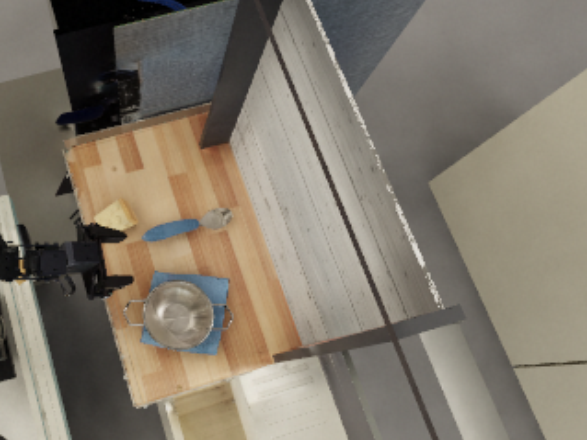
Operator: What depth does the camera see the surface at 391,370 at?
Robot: The surface at 391,370 lies at roughly 5 ft from the camera.
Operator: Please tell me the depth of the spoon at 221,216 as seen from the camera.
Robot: The depth at the spoon at 221,216 is 3 ft.
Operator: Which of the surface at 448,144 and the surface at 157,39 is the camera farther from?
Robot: As for the surface at 448,144 and the surface at 157,39, the farther away is the surface at 448,144.
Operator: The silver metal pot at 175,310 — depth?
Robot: The distance from the camera to the silver metal pot at 175,310 is 3 ft.
